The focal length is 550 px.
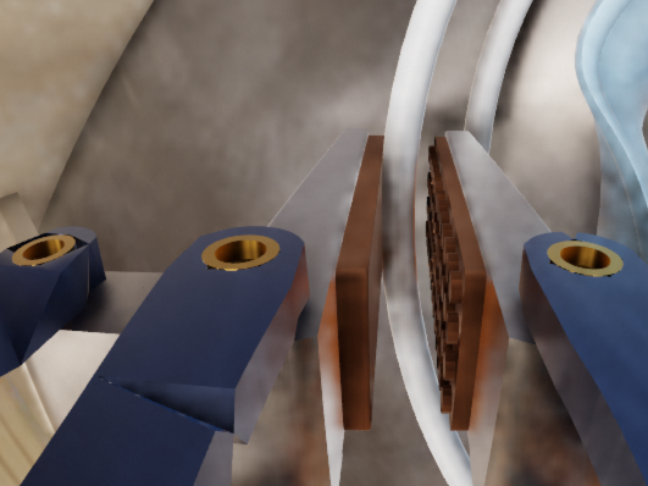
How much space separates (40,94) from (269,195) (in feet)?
0.294

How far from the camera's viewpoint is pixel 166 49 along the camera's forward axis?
0.541ft

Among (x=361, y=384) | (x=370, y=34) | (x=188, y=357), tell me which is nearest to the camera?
(x=188, y=357)

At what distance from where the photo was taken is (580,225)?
0.111 metres

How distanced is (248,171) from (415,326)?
0.092 meters

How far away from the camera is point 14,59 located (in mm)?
140

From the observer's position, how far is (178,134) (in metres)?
0.175

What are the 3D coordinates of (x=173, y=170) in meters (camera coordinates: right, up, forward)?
(-0.052, 0.025, 0.183)

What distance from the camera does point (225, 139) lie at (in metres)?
0.163

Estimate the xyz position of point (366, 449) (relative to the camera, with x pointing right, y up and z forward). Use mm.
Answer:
(14, -71, 179)

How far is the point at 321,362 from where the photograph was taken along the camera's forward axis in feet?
0.133

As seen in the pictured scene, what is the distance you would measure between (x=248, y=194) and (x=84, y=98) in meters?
0.081

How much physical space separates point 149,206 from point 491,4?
14.2 centimetres

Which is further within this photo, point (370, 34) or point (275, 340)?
point (370, 34)

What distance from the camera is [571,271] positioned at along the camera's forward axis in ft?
0.117

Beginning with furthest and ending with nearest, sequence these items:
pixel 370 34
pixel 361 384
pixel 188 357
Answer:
pixel 370 34, pixel 361 384, pixel 188 357

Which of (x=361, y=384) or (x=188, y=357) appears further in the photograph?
(x=361, y=384)

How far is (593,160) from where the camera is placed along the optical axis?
4.09 inches

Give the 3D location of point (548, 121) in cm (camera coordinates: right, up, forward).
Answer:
(4.7, 2.6, 10.7)

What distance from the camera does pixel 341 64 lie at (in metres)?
0.131

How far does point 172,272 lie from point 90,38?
0.152m

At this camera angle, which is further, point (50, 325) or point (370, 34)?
point (370, 34)
